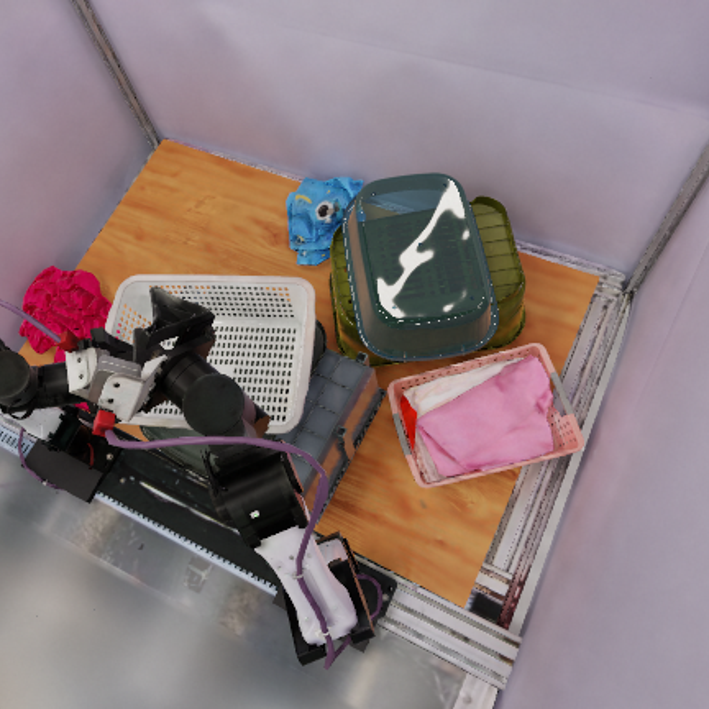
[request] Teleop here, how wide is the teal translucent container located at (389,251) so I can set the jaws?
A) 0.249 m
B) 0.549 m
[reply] A
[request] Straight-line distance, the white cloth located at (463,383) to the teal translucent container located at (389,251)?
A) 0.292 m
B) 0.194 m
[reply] A
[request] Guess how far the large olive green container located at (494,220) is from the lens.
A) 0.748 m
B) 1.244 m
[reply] B
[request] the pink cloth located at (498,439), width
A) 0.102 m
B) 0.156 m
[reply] B
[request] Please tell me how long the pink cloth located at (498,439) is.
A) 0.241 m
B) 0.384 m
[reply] A
